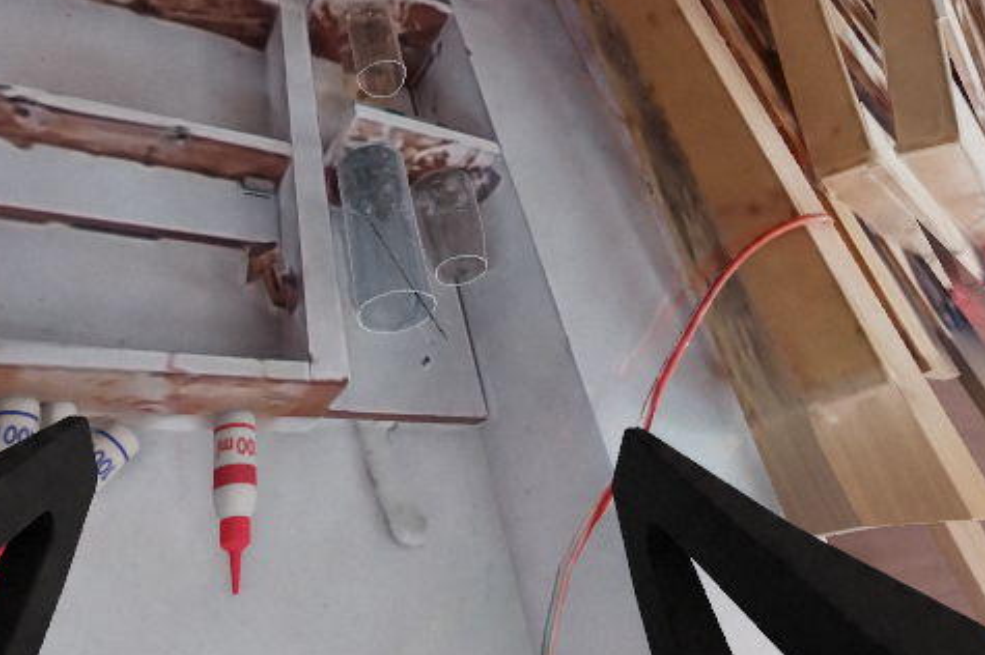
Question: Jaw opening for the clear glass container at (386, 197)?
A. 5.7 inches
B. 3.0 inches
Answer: B

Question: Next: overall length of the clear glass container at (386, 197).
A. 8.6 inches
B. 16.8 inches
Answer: A

